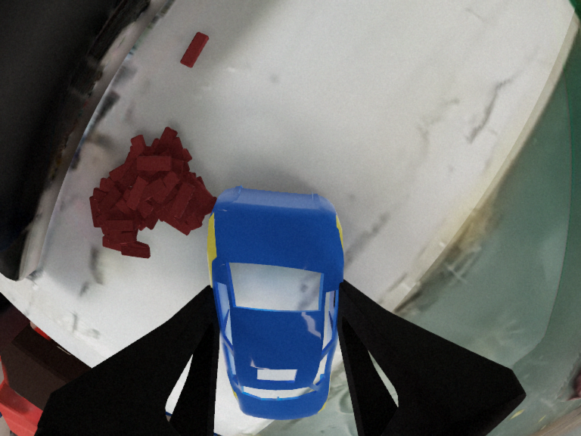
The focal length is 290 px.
the spot at 93,107 depth	9.5 cm
the spot at 250,359 camera depth	9.9 cm
the spot at 10,312 z-depth	30.2 cm
the spot at 54,131 z distance from camera	8.7 cm
farthest of the spot at 16,88 and the spot at 10,185	the spot at 10,185
estimated depth of the spot at 56,31	6.2 cm
the spot at 250,359 to the spot at 16,88 dist	12.8 cm
